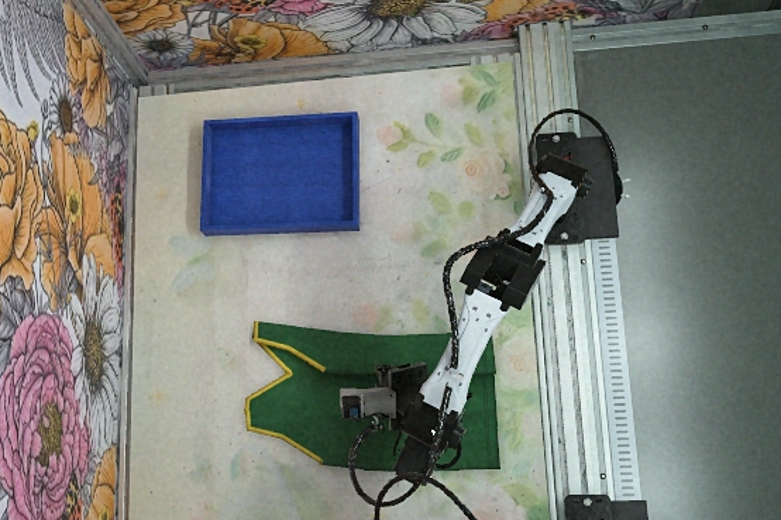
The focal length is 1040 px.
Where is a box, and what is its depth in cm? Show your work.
Pixel: (247, 182)
Edge pixels: (201, 176), (359, 171)
Span in the image = sqrt((359 - 201)^2 + (176 - 171)^2) = 158 px
Physical span: about 28.8 cm
Depth = focal length * physical span / span in the image = 1040 * 28.8 / 158 = 189.6 cm
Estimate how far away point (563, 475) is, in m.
1.685
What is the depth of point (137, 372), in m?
1.867
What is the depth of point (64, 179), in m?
1.667
